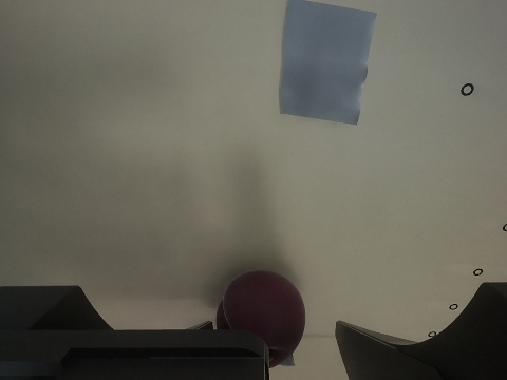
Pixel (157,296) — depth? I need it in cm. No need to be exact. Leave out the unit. 17
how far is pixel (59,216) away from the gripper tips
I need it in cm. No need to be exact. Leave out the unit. 15
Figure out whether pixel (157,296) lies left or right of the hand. left
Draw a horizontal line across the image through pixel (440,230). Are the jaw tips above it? no
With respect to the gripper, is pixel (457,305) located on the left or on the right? right
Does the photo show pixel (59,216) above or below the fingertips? above
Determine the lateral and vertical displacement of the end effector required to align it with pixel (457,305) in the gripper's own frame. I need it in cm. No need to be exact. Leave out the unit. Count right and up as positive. 14, -2
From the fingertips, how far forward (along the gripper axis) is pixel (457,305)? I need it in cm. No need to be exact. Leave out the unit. 4
